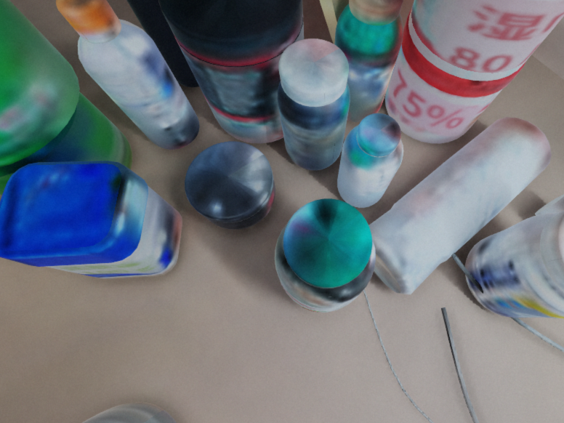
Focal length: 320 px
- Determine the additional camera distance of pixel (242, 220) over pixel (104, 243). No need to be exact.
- 6 centimetres
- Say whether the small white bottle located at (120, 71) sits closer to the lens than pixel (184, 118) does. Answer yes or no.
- yes
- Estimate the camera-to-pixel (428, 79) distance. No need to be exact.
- 21 centimetres
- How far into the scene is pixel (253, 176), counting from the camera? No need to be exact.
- 24 centimetres
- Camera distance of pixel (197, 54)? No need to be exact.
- 20 centimetres
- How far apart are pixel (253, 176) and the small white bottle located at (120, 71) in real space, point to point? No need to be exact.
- 10 centimetres
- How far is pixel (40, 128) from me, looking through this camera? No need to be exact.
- 20 centimetres
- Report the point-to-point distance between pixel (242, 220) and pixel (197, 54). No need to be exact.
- 11 centimetres
